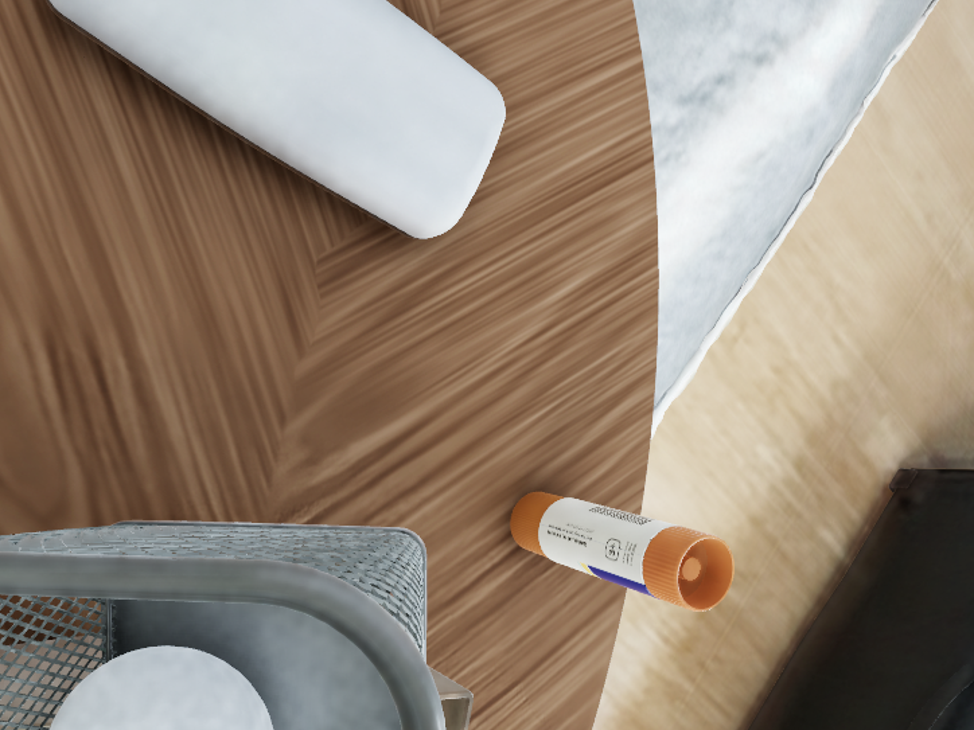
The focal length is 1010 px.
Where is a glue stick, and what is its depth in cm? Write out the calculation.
Location: (646, 569)
Opposite edges: (624, 587), (647, 517)
Size in the image = √((647 - 624)² + (587 - 517)²) = 74 px
Real size ≈ 2.6 cm
Depth = focal length · real size / size in the image = 1010 · 2.6 / 74 = 35.5 cm
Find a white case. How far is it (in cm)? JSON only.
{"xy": [420, 112], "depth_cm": 33.9}
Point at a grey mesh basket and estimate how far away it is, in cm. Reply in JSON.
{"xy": [338, 601], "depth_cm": 9.5}
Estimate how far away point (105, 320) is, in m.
0.337
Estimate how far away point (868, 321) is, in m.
1.913
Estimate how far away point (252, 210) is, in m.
0.355
